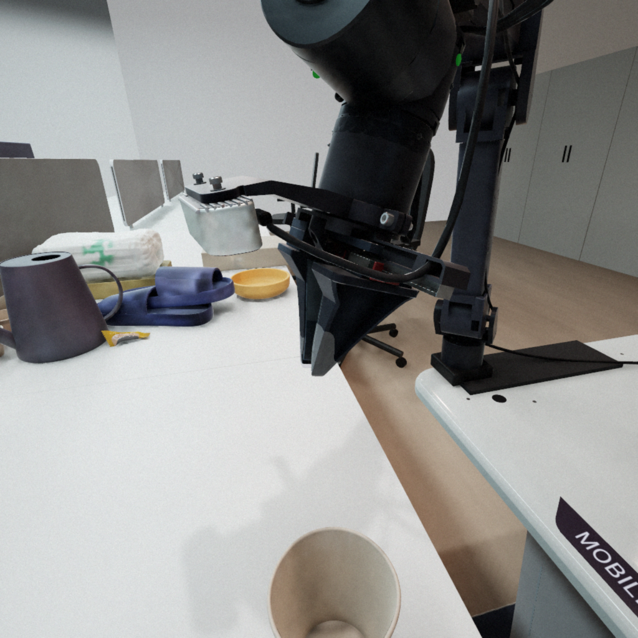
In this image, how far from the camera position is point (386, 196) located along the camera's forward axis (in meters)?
0.195

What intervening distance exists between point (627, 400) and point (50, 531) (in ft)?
2.324

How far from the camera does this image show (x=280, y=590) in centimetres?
22.1

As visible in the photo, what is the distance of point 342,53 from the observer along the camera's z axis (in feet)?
0.456

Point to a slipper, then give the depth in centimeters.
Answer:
(197, 281), 77.7 centimeters

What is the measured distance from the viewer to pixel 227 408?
0.510 m

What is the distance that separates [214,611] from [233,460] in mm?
155

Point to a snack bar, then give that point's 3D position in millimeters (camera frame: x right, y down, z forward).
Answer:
(116, 338), at (-388, 36, 694)

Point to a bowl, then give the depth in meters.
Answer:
(273,281), 0.997 meters

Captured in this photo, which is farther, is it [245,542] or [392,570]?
[245,542]

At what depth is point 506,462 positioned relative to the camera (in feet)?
1.349

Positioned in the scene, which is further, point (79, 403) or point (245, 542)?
point (79, 403)

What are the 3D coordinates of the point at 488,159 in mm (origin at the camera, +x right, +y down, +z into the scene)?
(189, -179, 404)

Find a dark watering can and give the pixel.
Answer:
(32, 293)

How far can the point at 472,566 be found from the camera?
40.14 inches

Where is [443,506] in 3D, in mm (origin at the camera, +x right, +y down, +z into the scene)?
(411, 620, 1193)

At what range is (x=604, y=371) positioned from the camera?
56.9 centimetres

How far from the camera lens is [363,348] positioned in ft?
7.183

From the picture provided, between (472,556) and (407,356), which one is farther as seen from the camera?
(407,356)

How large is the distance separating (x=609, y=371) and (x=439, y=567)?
462mm

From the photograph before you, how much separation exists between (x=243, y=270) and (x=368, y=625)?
3.307 ft
